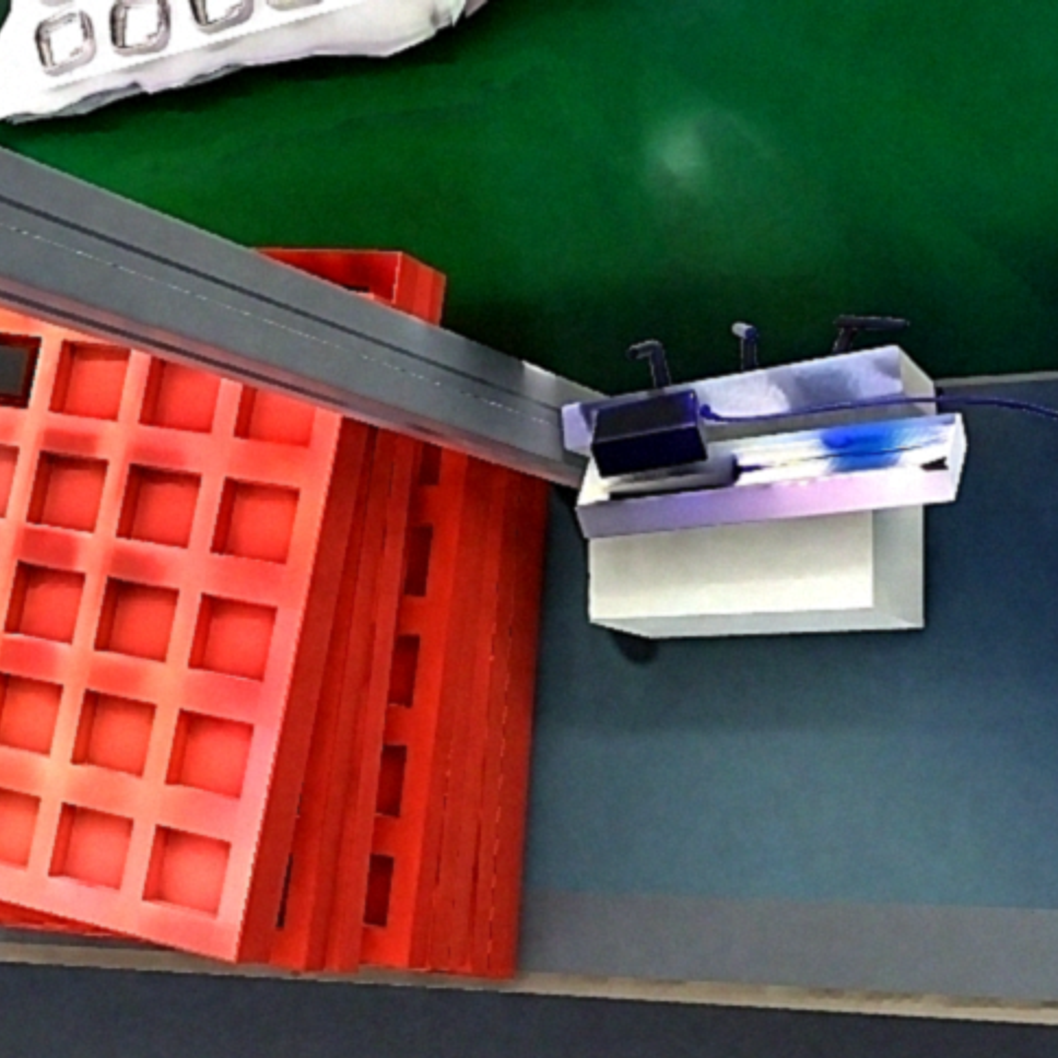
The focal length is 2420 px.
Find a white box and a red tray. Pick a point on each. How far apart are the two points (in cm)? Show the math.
White box: at (849, 420), depth ≈ 147.0 cm
Red tray: at (62, 617), depth ≈ 150.7 cm
Offset in the image plane ≈ 49.6 cm
Depth offset = 150.7 - 147.0 = 3.7 cm
Distance = √(offset in the image plane² + depth offset²) = √(49.6² + 3.7²) = 49.7 cm
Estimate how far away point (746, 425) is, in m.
1.457
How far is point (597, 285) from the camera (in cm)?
164.8
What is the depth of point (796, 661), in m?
1.555
